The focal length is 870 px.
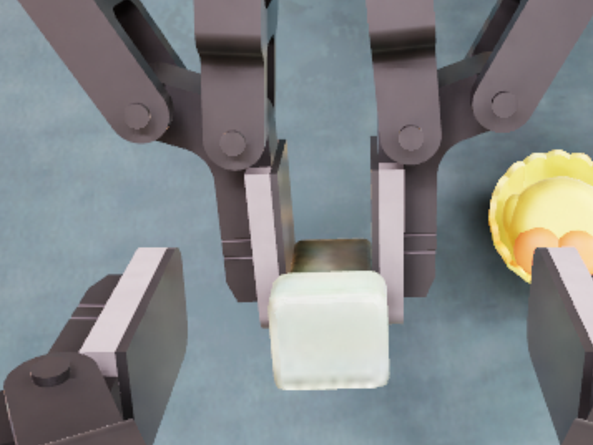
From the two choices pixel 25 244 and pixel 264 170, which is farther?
pixel 25 244

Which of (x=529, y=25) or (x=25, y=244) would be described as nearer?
(x=529, y=25)

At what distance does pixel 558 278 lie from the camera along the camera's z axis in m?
0.139

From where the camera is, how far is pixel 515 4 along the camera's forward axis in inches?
6.85

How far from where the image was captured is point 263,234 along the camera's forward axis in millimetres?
179

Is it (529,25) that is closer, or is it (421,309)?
(529,25)

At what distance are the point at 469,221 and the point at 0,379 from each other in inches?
6.14

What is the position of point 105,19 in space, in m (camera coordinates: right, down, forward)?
(-0.035, -0.038, 0.162)

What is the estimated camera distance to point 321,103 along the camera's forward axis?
0.997ft

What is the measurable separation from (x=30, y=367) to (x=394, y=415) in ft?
0.530

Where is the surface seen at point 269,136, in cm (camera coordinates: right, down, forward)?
(-0.5, -1.7, 17.7)

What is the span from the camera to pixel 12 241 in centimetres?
29.3

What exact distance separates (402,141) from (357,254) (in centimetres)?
3.4

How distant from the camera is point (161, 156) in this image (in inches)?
11.83

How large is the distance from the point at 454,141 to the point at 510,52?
2.2 centimetres

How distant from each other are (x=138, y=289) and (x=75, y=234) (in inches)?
6.24

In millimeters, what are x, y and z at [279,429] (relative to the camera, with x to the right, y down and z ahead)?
(-5, 62, 264)

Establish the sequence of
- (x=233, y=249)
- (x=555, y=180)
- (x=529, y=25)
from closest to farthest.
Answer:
1. (x=529, y=25)
2. (x=233, y=249)
3. (x=555, y=180)

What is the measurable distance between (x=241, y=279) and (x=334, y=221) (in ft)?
0.337

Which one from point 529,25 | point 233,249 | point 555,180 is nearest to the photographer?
point 529,25

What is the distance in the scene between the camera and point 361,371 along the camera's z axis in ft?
0.575

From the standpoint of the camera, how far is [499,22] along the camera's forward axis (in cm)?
17.6

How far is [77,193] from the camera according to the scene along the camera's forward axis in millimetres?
298
